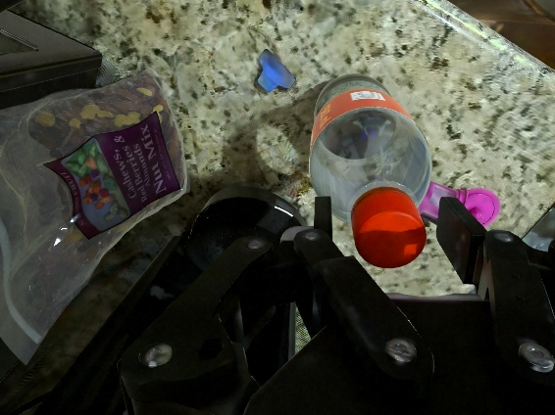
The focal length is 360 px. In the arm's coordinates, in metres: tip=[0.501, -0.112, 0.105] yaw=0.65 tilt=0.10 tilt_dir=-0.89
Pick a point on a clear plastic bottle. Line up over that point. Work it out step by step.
Clear plastic bottle: pixel (349, 161)
Going straight down, the gripper lands at: (355, 124)
Offset right in the image ~ -0.015 m
Offset up in the image ~ 0.019 m (measured parallel to the ground, though from here the point appears below the landing spot)
Image right, in the arm's axes = (cos(yaw), sin(yaw)) = (cos(0.65), sin(0.65)) = (0.796, 0.605)
Image up, in the arm's axes = (-sin(yaw), cos(yaw)) = (-0.605, 0.796)
Move = offset right * image right + offset up * image up = -0.015 * (0.796, 0.605) + 0.019 * (-0.605, 0.796) = (-0.023, 0.006) m
Goal = tip + move = (0.501, -0.112) + (-0.023, 0.006) = (0.478, -0.106) m
Length of the move = sqrt((-0.023)**2 + 0.006**2) = 0.024 m
Lined up before the move (within 0.02 m)? 0.024 >= 0.02, so no
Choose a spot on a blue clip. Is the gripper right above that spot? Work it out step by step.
Blue clip: pixel (277, 69)
Going straight down, the gripper lands at: (355, 124)
Offset right in the image ~ -0.068 m
Offset up in the image ~ 0.038 m
Image right, in the arm's axes = (cos(yaw), sin(yaw)) = (cos(0.65), sin(0.65)) = (0.796, 0.605)
Image up, in the arm's axes = (-sin(yaw), cos(yaw)) = (-0.605, 0.796)
Move = offset right * image right + offset up * image up = -0.068 * (0.796, 0.605) + 0.038 * (-0.605, 0.796) = (-0.077, -0.011) m
Goal = tip + move = (0.501, -0.112) + (-0.077, -0.011) = (0.424, -0.123) m
Length of the move = sqrt((-0.077)**2 + (-0.011)**2) = 0.078 m
Lined up (within 0.02 m)? 0.078 >= 0.02, so no
